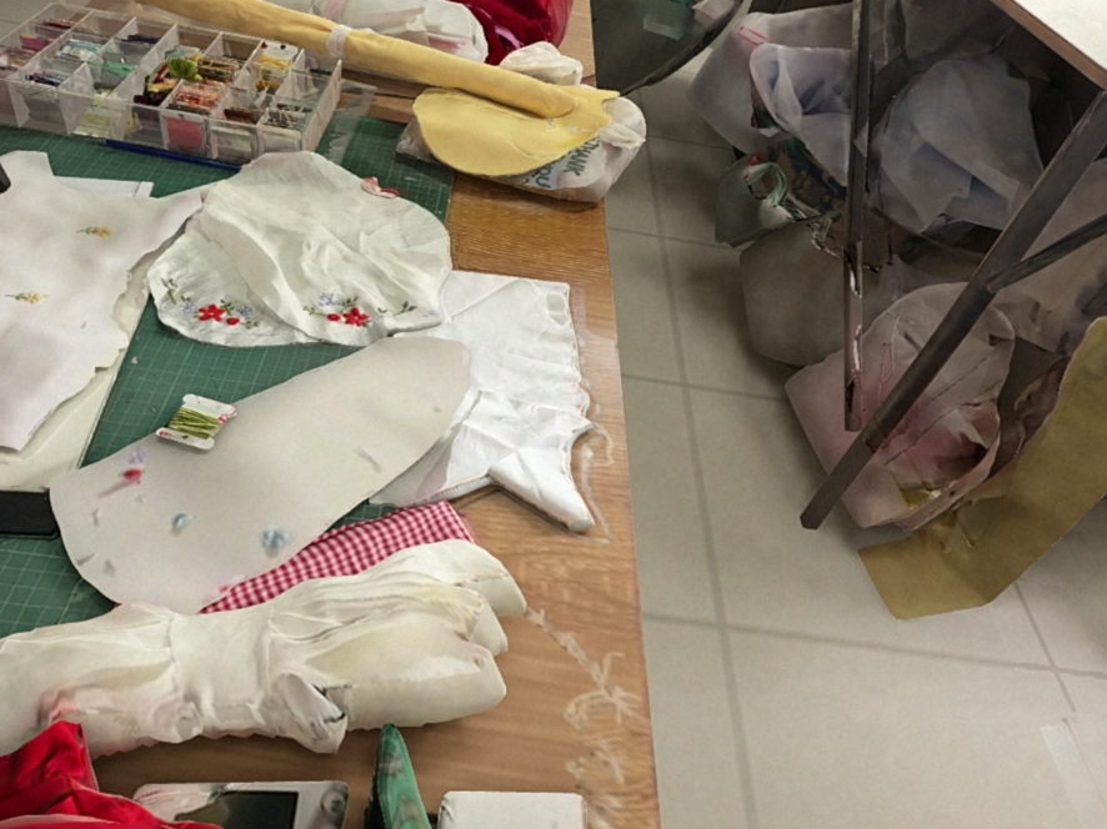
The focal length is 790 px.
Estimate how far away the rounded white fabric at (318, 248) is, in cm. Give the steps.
Real span ~ 22.8 cm
Endpoints: (166, 250), (449, 247)
Span in pixels = sqrt((449 - 166)**2 + (250 - 247)**2) = 283 px
Distance from the camera = focal length * real span / span in pixels = 790 * 22.8 / 283 = 63.6 cm
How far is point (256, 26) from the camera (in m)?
0.79
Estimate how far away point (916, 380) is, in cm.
123.0
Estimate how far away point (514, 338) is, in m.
0.62
